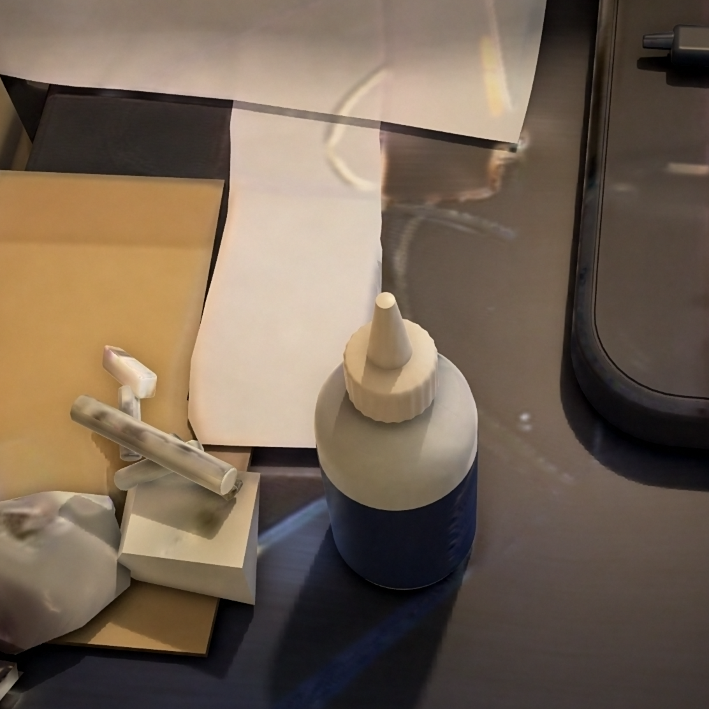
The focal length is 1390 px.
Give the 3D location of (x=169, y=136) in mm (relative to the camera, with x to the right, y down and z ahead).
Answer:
(-61, -72, 461)

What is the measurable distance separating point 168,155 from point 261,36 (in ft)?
0.186

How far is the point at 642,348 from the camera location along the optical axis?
382 mm

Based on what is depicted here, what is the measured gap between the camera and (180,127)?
18.20 inches

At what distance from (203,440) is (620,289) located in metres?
0.126

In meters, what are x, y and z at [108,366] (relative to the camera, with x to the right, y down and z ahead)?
(-0.068, 0.003, 0.385)

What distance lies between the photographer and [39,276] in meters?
0.430

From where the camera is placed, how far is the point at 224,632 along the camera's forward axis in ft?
1.216

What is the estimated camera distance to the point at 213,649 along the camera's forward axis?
0.368 metres

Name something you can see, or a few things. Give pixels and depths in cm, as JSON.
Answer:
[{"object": "crumpled translucent bag", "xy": [30, 567], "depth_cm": 36.9}, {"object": "small off-white block", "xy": [176, 521], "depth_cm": 36.0}]

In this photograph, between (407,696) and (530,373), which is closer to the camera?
(407,696)

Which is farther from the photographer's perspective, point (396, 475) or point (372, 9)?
point (372, 9)

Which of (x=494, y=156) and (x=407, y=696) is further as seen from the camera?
(x=494, y=156)

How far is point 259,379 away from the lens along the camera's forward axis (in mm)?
403

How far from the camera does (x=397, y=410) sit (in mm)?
304

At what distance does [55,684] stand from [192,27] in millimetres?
232

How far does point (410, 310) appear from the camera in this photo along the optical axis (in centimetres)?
41.9

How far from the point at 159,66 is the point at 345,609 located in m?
0.205
